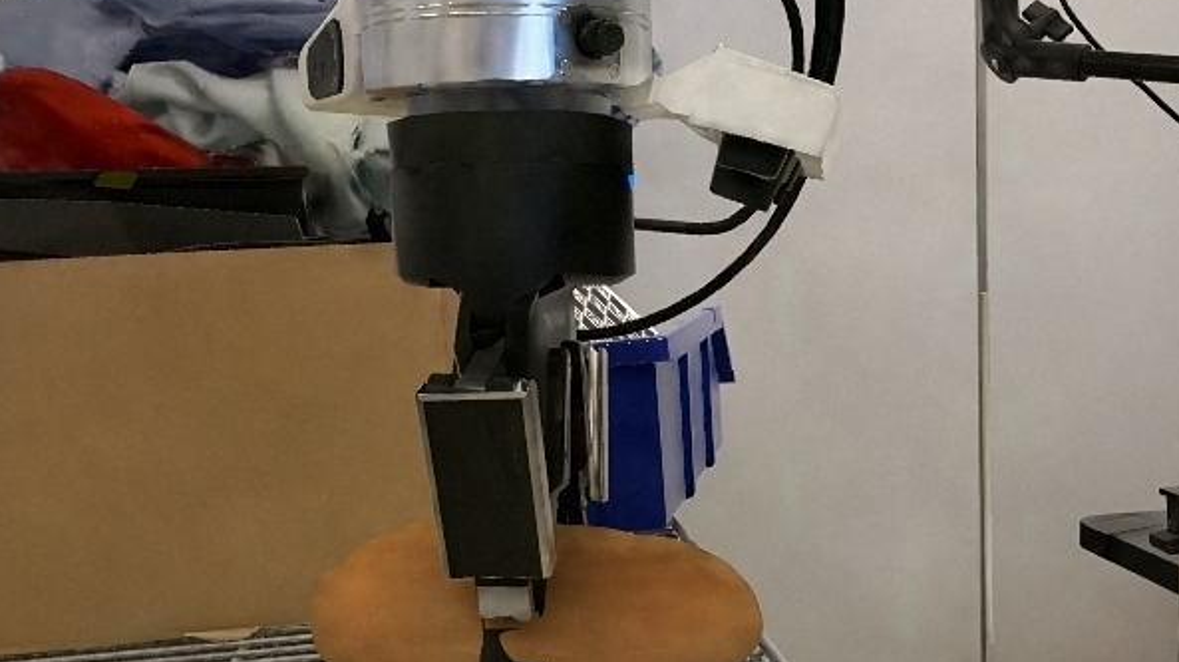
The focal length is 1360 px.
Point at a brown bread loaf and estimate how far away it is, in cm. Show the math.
Location: (663, 657)
Opposite edges: (308, 609), (763, 631)
Span in pixels = sqrt((763 - 308)**2 + (631 - 609)**2) = 456 px
Real span ~ 14.5 cm
Depth = focal length * real span / span in pixels = 1360 * 14.5 / 456 = 43.2 cm
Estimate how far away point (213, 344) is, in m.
0.774
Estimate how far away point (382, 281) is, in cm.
80.4
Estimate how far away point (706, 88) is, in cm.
35.4
